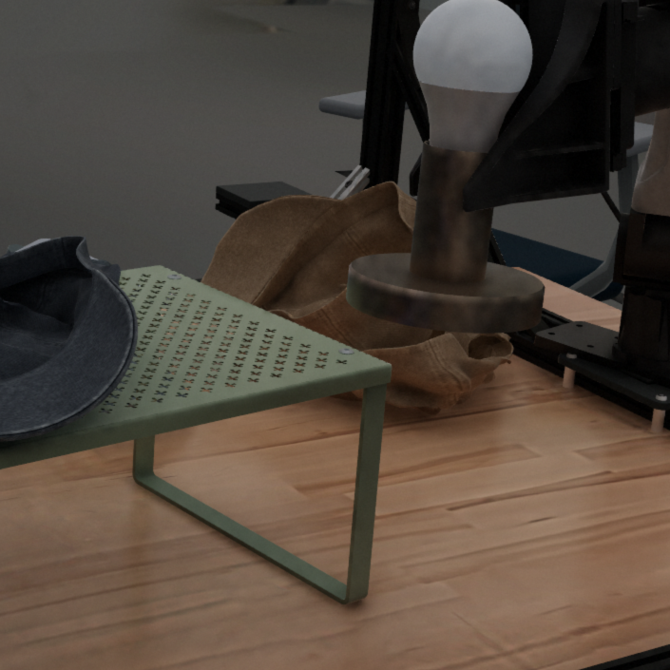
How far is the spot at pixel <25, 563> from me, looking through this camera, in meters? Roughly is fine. 1.1 m.
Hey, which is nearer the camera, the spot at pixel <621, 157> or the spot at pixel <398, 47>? The spot at pixel <621, 157>.
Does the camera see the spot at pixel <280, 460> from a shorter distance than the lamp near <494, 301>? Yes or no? No.
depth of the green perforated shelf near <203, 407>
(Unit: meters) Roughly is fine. 0.9 m.
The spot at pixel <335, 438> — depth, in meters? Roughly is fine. 1.3 m.
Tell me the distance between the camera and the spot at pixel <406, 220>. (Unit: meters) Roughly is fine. 1.4 m.
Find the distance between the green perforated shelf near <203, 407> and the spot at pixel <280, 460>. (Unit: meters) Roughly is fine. 0.3 m.
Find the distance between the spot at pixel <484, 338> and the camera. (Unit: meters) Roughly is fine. 1.5 m.
